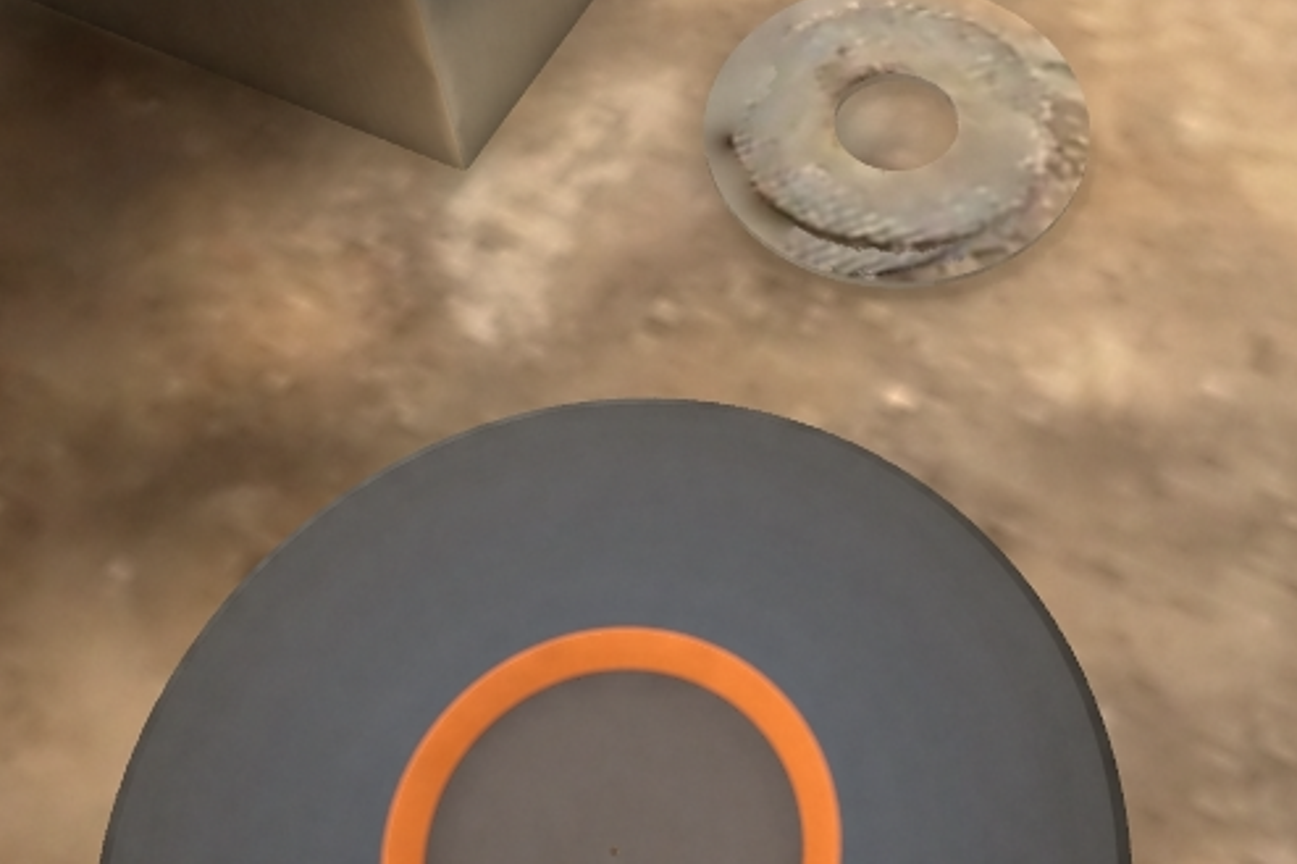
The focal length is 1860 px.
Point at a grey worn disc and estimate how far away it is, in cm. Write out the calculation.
Location: (1046, 122)
Opposite edges: (703, 135), (1089, 135)
Span in the image = 1089 - 703 = 386 px
Real span ≈ 7.7 cm
Distance from the camera = focal length · real span / span in the image = 1860 · 7.7 / 386 = 37.1 cm
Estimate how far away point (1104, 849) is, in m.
0.191
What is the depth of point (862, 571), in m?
0.210
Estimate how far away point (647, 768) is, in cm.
20.0
